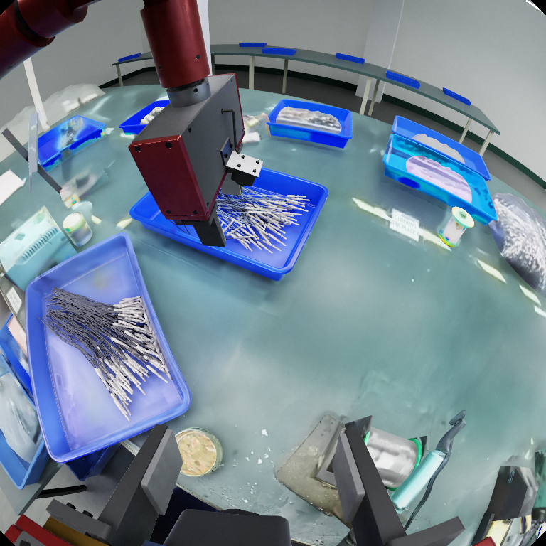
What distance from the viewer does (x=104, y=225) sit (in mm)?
529

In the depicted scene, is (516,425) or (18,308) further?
(18,308)

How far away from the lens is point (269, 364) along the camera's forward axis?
0.38m

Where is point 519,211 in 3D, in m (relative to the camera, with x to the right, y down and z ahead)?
(0.809, -0.202, 0.559)

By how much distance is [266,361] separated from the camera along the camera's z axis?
0.38 meters

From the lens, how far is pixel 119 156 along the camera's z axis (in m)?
0.72

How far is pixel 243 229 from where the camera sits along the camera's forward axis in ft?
1.67

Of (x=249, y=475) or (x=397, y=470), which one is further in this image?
(x=249, y=475)

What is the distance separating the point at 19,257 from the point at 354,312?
66.3 centimetres

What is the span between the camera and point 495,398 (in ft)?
1.08

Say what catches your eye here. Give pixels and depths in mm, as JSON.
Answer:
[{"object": "thin wires", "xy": [269, 210], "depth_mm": 543}, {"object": "blue tray", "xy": [79, 129], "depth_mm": 921}, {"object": "soldering iron", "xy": [418, 480], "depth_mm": 146}, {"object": "iron holder stand", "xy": [319, 436], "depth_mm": 311}]

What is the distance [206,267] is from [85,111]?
1.58 m

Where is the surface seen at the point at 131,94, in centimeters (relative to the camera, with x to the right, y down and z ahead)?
(-90.6, -113.8, 120.4)

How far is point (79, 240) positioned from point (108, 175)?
0.30 m

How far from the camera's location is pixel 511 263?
0.53 metres

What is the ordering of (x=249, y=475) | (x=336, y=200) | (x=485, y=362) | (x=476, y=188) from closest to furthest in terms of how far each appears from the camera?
(x=249, y=475) < (x=485, y=362) < (x=336, y=200) < (x=476, y=188)

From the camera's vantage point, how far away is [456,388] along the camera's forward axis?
0.35 metres

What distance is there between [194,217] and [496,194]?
1.00 m
